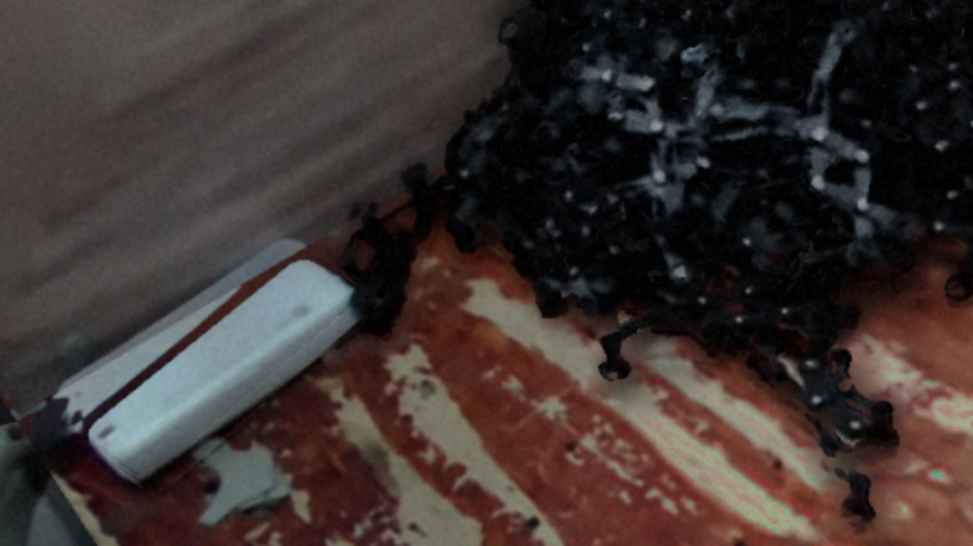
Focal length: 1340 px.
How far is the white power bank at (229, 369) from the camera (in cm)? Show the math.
Real size: about 15.0 cm
Edge pixels: (115, 468), (340, 275)
Apparent size = sqrt((340 - 115)^2 + (468 - 275)^2) = 296 px
Distance = focal length * real size / apparent size = 1340 * 15.0 / 296 = 67.9 cm
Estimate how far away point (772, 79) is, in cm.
64.0
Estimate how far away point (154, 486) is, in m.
0.647
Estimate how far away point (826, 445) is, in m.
0.584
